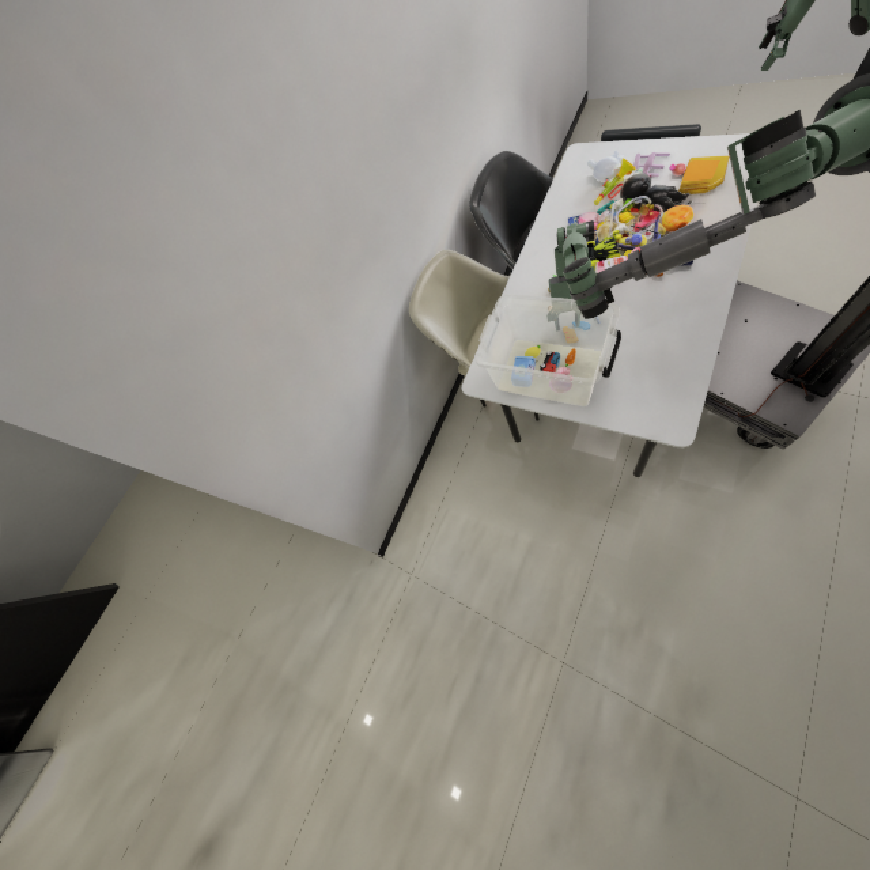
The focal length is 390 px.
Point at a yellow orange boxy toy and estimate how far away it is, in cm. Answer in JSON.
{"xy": [707, 178], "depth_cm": 151.6}
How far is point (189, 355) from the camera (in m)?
0.982
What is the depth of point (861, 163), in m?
0.781
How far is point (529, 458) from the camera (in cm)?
210.4
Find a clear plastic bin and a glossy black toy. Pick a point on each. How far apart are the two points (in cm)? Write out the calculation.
Clear plastic bin: at (592, 344), depth ≈ 140.2 cm
Glossy black toy: at (639, 184), depth ≈ 154.6 cm
Difference in the image plane ≈ 71.0 cm
Depth difference = 154.6 − 140.2 = 14.4 cm
Total distance = √(difference in the image plane² + depth difference²) = √(71.0² + 14.4²) = 72.4 cm
